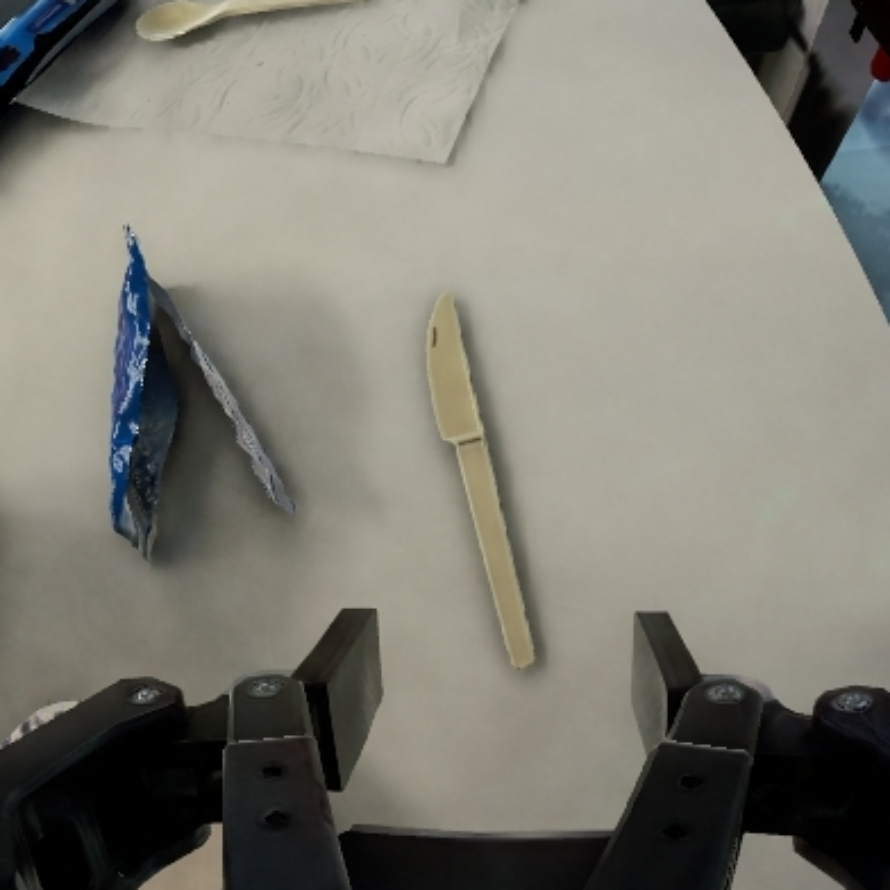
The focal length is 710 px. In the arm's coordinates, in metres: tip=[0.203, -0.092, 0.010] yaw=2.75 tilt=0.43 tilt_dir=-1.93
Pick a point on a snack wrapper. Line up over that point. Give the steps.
Snack wrapper: pixel (141, 443)
Spot straight below the gripper: (518, 650)
Offset right in the image ≈ -0.155 m
Offset up in the image ≈ 0.076 m
Image right, in the arm's axes = (cos(yaw), sin(yaw)) = (cos(2.75), sin(2.75)) = (-0.924, 0.382)
Image up, in the arm's axes = (-sin(yaw), cos(yaw)) = (-0.382, -0.924)
Move = offset right × image right + offset up × image up = -0.155 × (-0.924, 0.382) + 0.076 × (-0.382, -0.924) = (0.114, -0.129) m
Target = tip + move = (0.203, -0.092) + (0.114, -0.129) = (0.317, -0.221) m
Length of the move = √(0.114² + (-0.129)²) = 0.172 m
Lined up to begin with (within 0.02 m)? 0.172 ≥ 0.02, so no
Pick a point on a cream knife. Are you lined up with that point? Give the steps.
Cream knife: pixel (450, 393)
Spot straight below the gripper: (518, 650)
Offset right in the image ≈ -0.026 m
Offset up in the image ≈ 0.094 m
Image right, in the arm's axes = (cos(yaw), sin(yaw)) = (cos(2.75), sin(2.75)) = (-0.924, 0.382)
Image up, in the arm's axes = (-sin(yaw), cos(yaw)) = (-0.382, -0.924)
Move = offset right × image right + offset up × image up = -0.026 × (-0.924, 0.382) + 0.094 × (-0.382, -0.924) = (-0.012, -0.097) m
Target = tip + move = (0.203, -0.092) + (-0.012, -0.097) = (0.191, -0.189) m
Length of the move = √((-0.012)² + (-0.097)²) = 0.098 m
Lined up (within 0.02 m)? 0.098 ≥ 0.02, so no
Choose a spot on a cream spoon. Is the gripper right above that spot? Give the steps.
Cream spoon: pixel (157, 19)
Spot straight below the gripper: (518, 650)
Offset right in the image ≈ -0.221 m
Offset up in the image ≈ 0.343 m
Image right, in the arm's axes = (cos(yaw), sin(yaw)) = (cos(2.75), sin(2.75)) = (-0.924, 0.382)
Image up, in the arm's axes = (-sin(yaw), cos(yaw)) = (-0.382, -0.924)
Move = offset right × image right + offset up × image up = -0.221 × (-0.924, 0.382) + 0.343 × (-0.382, -0.924) = (0.073, -0.401) m
Target = tip + move = (0.203, -0.092) + (0.073, -0.401) = (0.276, -0.493) m
Length of the move = √(0.073² + (-0.401)²) = 0.408 m
Lined up (within 0.02 m)? 0.408 ≥ 0.02, so no
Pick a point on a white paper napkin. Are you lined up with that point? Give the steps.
White paper napkin: pixel (362, 69)
Spot straight below the gripper: (518, 650)
Offset right in the image ≈ -0.081 m
Offset up in the image ≈ 0.277 m
Image right, in the arm's axes = (cos(yaw), sin(yaw)) = (cos(2.75), sin(2.75)) = (-0.924, 0.382)
Image up, in the arm's axes = (-sin(yaw), cos(yaw)) = (-0.382, -0.924)
Move = offset right × image right + offset up × image up = -0.081 × (-0.924, 0.382) + 0.277 × (-0.382, -0.924) = (-0.031, -0.287) m
Target = tip + move = (0.203, -0.092) + (-0.031, -0.287) = (0.172, -0.379) m
Length of the move = √((-0.031)² + (-0.287)²) = 0.289 m
Lined up (within 0.02 m)? 0.289 ≥ 0.02, so no
